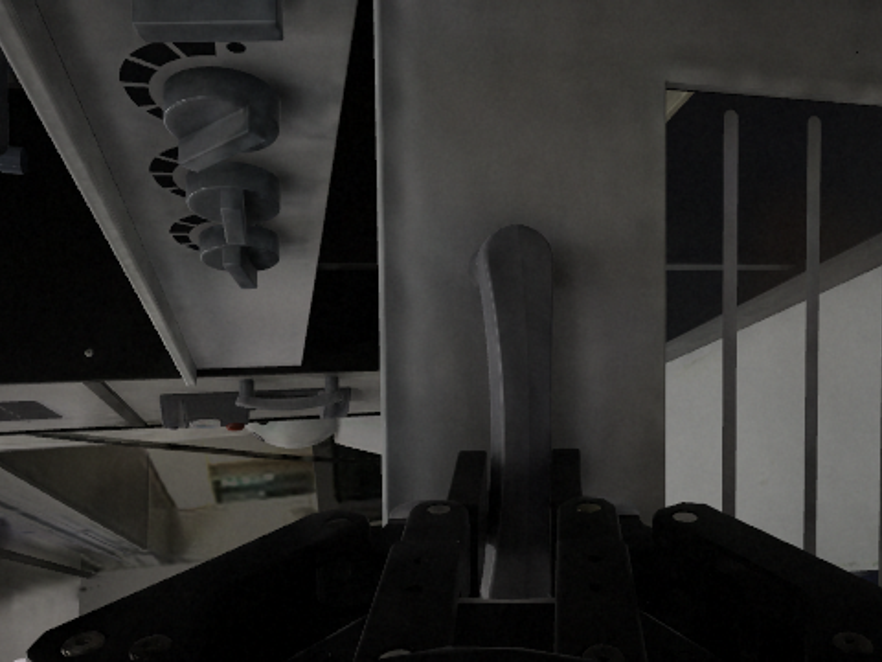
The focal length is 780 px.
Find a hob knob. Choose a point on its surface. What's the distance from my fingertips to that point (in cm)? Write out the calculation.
Where the fingertips would meet: pixel (519, 489), depth ≈ 19.9 cm
Hob knob: pixel (210, 116), depth ≈ 27.4 cm
Ahead = object depth − fingertip depth = 27.4 − 19.9 = 7.5 cm
Right of the fingertips ≈ -11.0 cm
Down from the fingertips ≈ -11.6 cm
Total distance = √(ahead² + right² + down²) = √(7.5² + (-11.0)² + (-11.6)²) = 17.7 cm
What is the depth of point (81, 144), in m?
0.282
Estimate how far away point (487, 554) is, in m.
0.193
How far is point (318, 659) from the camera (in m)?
0.107
